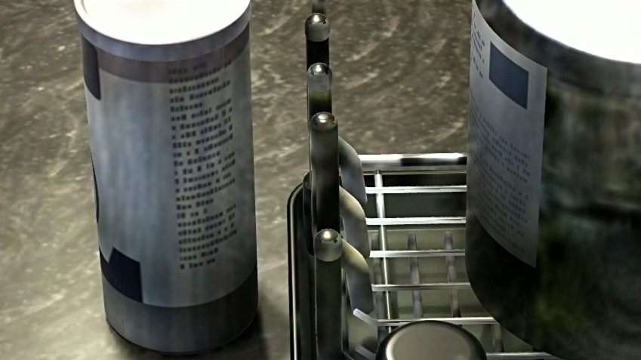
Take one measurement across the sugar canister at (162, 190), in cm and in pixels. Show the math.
Physical span: about 7.3 cm
Endpoints: (94, 194), (254, 186)
Span in pixels = sqrt((254 - 94)^2 + (194 - 186)^2) = 160 px
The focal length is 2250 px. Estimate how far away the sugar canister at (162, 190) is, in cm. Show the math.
Distance from the camera = focal length * physical span / span in pixels = 2250 * 7.3 / 160 = 102.7 cm
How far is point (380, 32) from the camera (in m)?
1.284
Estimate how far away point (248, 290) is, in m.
1.070
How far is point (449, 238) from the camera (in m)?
1.112
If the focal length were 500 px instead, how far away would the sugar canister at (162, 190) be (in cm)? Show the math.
Distance from the camera = focal length * physical span / span in pixels = 500 * 7.3 / 160 = 22.8 cm
